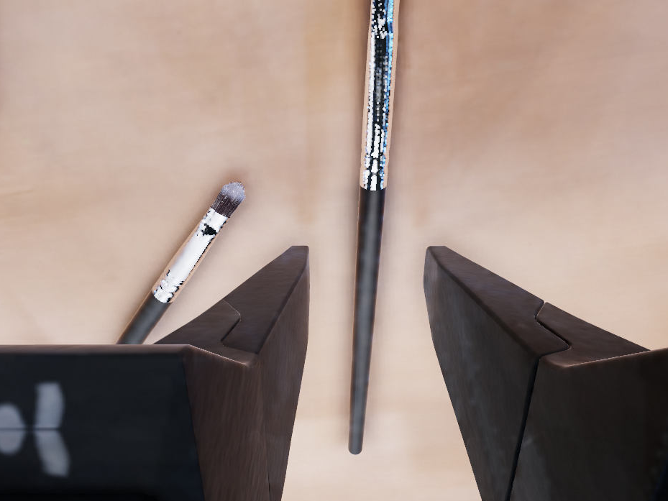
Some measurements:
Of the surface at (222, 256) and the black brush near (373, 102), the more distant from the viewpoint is the surface at (222, 256).
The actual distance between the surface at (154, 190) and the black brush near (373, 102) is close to 5.4 cm.
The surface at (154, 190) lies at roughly 11.1 cm from the camera.
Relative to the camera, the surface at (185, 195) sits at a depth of 11.2 cm.
